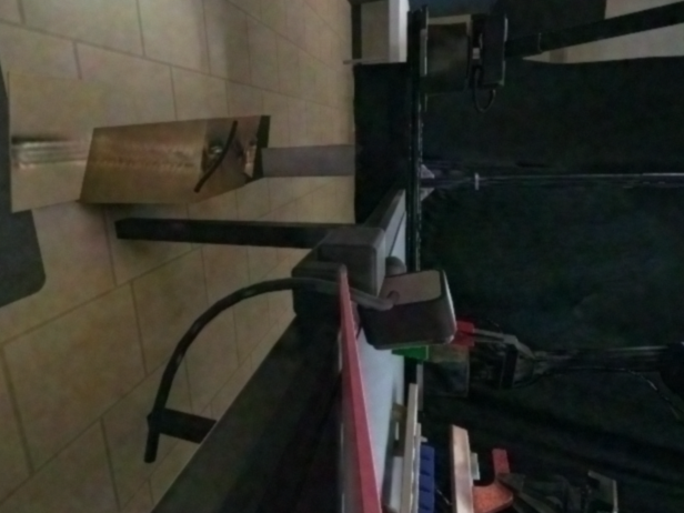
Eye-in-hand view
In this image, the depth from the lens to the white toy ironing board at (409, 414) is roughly 444mm.
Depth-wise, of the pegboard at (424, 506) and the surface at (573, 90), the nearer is the pegboard at (424, 506).
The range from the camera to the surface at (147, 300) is 1050mm.
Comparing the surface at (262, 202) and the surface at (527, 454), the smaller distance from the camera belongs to the surface at (527, 454).
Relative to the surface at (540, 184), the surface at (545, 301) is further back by 173mm.
